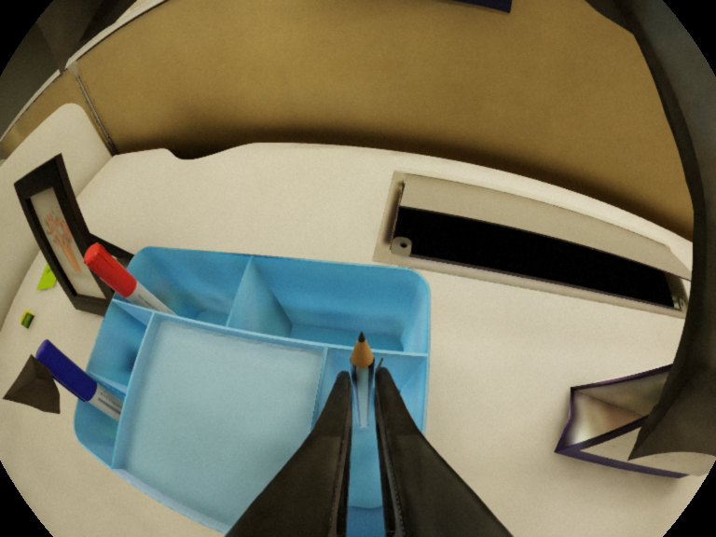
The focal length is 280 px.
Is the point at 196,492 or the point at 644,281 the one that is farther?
the point at 644,281

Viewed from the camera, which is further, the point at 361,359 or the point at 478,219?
the point at 478,219

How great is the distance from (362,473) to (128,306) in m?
0.193

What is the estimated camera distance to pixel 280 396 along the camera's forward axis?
11.4 centimetres

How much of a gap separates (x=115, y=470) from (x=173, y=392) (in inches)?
2.46

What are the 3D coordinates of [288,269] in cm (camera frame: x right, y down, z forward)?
(-3.9, 0.1, 15.4)

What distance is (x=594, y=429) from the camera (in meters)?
0.151

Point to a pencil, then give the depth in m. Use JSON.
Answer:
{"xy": [358, 357], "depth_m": 0.078}

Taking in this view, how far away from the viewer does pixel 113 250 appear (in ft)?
0.818

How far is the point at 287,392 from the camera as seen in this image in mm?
115

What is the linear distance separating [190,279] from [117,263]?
0.067 m

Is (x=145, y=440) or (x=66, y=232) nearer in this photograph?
(x=145, y=440)

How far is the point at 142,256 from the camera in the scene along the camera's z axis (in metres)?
0.159

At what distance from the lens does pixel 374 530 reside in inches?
4.09

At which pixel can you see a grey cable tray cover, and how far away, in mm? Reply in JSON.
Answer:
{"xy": [442, 199], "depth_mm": 265}

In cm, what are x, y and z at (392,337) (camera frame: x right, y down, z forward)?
(2.7, 5.6, 22.0)

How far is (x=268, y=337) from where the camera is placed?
0.122 meters

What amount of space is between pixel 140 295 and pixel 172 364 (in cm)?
5.6

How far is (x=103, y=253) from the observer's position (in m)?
0.110
